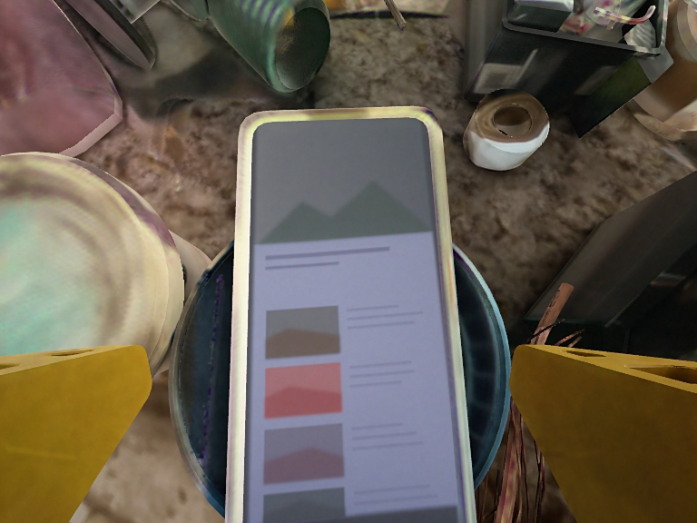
Can you tell how far the spot at (505, 499) is from the camera? Roughly 121 mm.
Can you tell how far the tape roll seen at (498, 156) is from the camera? Roughly 196 mm.
Can you tell how far the smartphone seen at (331, 280) is from the camera? Roughly 98 mm.
Can you tell how far the spot at (340, 315) is from the camera? Roughly 96 mm.
Can you tell how far the spot at (119, 386) is from the camera? Roughly 63 mm.
Can you tell how far the spot at (113, 207) is from the camera? Roughly 116 mm.
